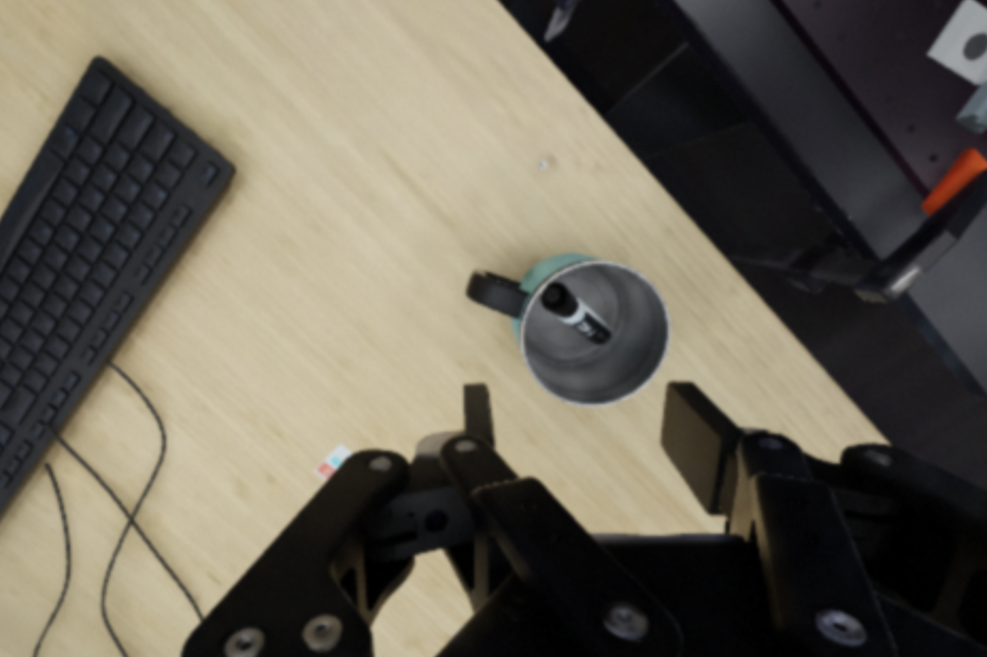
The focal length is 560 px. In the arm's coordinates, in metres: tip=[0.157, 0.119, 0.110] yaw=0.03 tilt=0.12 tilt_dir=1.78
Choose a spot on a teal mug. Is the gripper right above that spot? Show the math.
Teal mug: at (609, 283)
Going straight down, the gripper lands at: (524, 315)
Gap right in the image ≈ 0.070 m
Gap up in the image ≈ 0.012 m
Image right, in the arm's axes = (cos(yaw), sin(yaw)) = (cos(0.03), sin(0.03)) = (1.000, 0.030)
Image up, in the arm's axes = (-sin(yaw), cos(yaw)) = (-0.030, 1.000)
Move = gap right × image right + gap up × image up = 0.070 × (1.000, 0.030) + 0.012 × (-0.030, 1.000) = (0.070, 0.014) m
Target = tip + move = (0.157, 0.119) + (0.070, 0.014) = (0.227, 0.133) m
Distance to move = √(0.070² + 0.014²) = 0.071 m
Lined up (within 0.02 m)? 0.071 ≥ 0.02, so no
